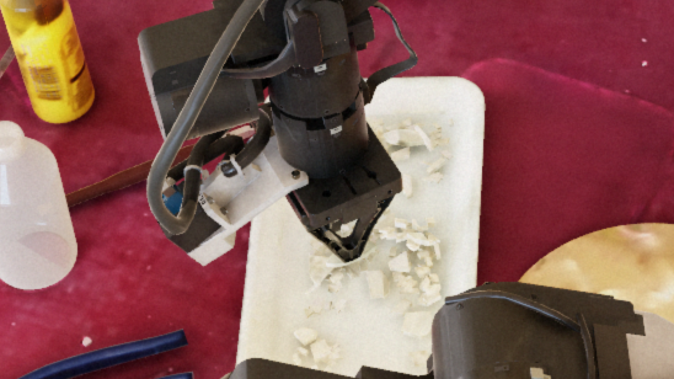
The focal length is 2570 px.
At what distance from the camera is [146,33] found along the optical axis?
1518mm

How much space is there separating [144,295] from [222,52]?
32.4 cm

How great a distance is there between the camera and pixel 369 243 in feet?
5.582

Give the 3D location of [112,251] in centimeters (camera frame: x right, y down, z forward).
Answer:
(-15.2, 4.2, 173.8)

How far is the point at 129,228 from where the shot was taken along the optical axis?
1.750m

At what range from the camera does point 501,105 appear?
178.5cm

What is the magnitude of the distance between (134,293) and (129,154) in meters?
0.124

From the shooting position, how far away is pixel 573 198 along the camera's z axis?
172.4cm

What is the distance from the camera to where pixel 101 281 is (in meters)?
1.723

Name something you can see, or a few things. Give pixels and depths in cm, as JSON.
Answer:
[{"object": "yellow bottle", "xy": [68, 73], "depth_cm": 178.2}, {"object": "small translucent plastic bottle", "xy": [33, 187], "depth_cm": 165.4}, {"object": "blue handled pliers", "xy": [43, 375], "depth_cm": 165.8}]

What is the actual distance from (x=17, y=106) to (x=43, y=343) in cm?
21.7

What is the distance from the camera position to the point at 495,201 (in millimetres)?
1730

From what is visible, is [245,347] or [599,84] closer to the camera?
[245,347]

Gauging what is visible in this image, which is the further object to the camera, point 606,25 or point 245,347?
point 606,25

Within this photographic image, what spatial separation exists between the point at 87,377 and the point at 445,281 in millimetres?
242

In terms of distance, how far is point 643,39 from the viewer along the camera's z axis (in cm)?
181.0

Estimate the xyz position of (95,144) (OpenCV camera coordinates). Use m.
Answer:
(-0.170, -0.031, 1.803)

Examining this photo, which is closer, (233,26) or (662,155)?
(233,26)
